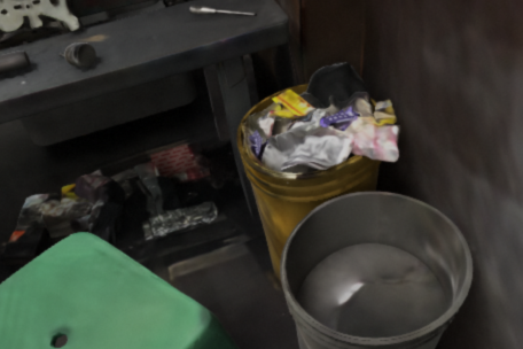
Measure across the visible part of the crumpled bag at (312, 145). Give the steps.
Actual size ≈ 12.9 cm
Endpoints: (277, 145), (354, 145)
Size in the image = 354 − 277 = 77 px
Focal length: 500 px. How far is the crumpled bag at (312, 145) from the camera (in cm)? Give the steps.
Depth = focal length × actual size ÷ size in the image = 500 × 12.9 ÷ 77 = 83.8 cm
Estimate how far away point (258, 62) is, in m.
1.200
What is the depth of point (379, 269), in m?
0.890
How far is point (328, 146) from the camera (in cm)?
81.1
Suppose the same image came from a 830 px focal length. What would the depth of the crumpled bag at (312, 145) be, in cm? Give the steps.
Depth = focal length × actual size ÷ size in the image = 830 × 12.9 ÷ 77 = 139.1 cm
